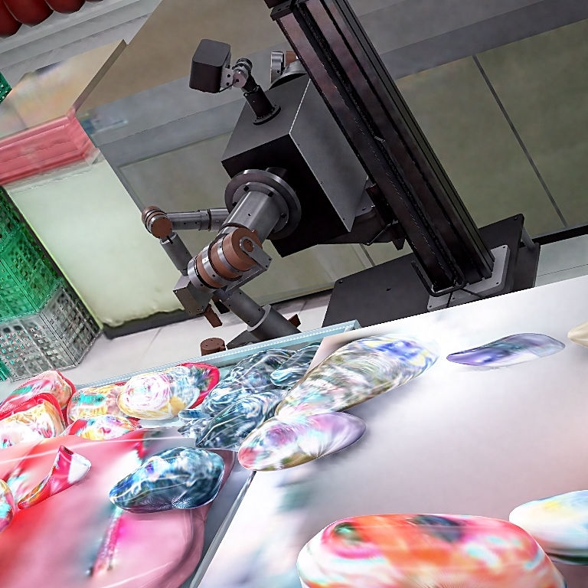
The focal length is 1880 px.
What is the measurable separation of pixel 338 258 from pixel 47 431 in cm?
175.8

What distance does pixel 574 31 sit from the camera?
15.334 ft

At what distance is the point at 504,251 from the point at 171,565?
1.463 m

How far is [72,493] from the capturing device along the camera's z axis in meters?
3.497

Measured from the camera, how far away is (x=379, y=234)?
4.251 meters

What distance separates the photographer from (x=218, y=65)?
4.111 metres

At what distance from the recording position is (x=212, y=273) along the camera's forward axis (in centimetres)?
390.5

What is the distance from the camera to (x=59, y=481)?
11.535 ft

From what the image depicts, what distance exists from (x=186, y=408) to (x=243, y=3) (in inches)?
80.31

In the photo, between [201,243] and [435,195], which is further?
[201,243]

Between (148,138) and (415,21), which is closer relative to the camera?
(415,21)

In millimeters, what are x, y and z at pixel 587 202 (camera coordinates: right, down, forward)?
(778, -242, 4986)

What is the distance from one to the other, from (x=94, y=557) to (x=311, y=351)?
1.908ft

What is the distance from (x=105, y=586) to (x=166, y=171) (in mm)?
2364

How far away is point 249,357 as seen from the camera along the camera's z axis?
3671mm

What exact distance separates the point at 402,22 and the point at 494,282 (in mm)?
890

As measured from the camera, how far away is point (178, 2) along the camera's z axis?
578.5cm

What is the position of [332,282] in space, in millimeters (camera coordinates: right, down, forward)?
(112, -34, 5471)

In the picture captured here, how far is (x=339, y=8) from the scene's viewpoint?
4002mm

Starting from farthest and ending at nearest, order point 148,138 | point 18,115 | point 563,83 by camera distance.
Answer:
1. point 18,115
2. point 148,138
3. point 563,83

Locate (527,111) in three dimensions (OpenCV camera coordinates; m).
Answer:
(0.603, -0.473, 4.871)

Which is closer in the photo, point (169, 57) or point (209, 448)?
point (209, 448)

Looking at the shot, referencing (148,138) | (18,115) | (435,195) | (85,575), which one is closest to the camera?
(85,575)
